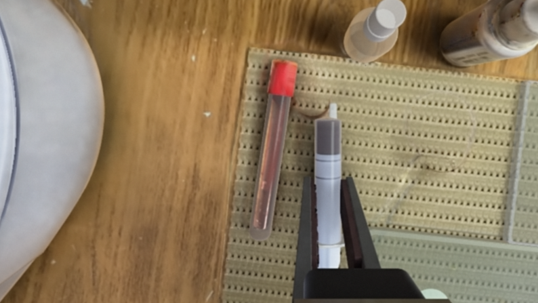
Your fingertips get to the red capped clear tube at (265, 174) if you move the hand 4 centimeters left, 1 centimeter up and 1 centimeter forward.
